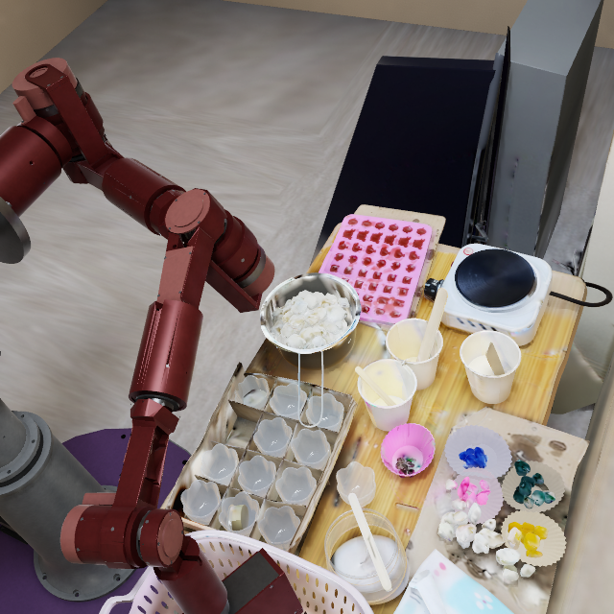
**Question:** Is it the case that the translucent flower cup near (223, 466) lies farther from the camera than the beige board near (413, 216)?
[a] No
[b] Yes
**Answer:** [a] No

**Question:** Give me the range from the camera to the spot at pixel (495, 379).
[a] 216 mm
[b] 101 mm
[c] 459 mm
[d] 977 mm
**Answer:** [d] 977 mm

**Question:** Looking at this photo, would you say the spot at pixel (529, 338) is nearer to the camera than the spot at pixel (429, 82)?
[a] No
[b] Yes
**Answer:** [b] Yes

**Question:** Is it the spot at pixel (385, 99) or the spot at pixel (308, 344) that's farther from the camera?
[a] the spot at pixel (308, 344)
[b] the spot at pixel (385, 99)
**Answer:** [b] the spot at pixel (385, 99)

